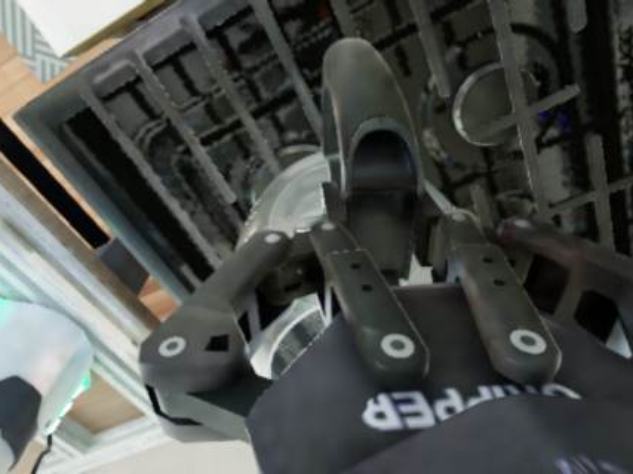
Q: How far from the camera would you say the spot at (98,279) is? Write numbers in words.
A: Fifty centimetres.
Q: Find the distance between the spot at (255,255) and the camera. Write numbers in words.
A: Eleven centimetres.
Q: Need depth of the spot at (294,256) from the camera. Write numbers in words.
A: Twelve centimetres.
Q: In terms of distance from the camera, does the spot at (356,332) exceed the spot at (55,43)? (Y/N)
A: N.
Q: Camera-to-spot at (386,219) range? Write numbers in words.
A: Fourteen centimetres.
